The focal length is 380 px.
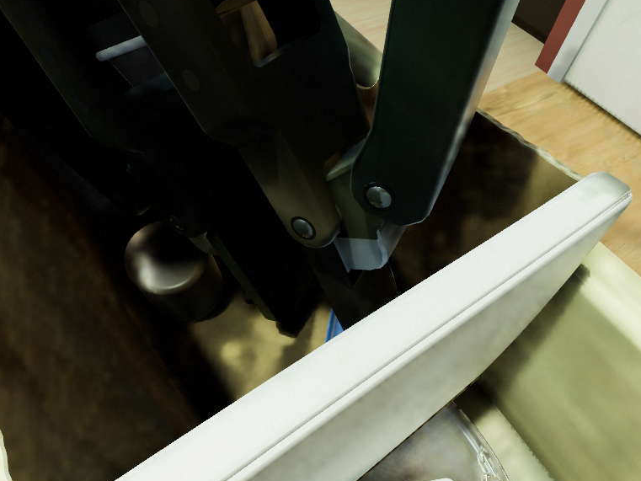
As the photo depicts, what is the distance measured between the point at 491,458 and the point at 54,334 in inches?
4.73

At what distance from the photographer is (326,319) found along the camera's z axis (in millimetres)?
134

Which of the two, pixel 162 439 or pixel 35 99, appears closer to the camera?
pixel 162 439

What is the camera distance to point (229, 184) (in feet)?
0.33

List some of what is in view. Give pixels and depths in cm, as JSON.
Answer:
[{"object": "round container", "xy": [171, 253], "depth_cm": 12.9}]

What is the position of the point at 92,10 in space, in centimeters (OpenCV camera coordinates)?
(-3.9, -3.9, 7.1)

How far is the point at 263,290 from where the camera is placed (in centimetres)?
11.2

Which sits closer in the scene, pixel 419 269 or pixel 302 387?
pixel 302 387

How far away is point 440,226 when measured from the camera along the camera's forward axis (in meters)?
0.10

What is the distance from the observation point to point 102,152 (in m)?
0.11

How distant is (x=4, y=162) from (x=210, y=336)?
7.3cm

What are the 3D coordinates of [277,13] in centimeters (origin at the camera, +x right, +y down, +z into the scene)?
(-0.8, -4.3, 7.6)

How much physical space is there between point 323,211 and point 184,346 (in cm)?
8.7

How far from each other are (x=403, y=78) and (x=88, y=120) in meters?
0.07

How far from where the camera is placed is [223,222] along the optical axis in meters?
0.10

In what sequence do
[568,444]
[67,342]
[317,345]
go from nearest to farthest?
[67,342] < [568,444] < [317,345]

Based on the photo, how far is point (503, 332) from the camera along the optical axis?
0.07 m

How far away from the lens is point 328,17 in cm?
7.4
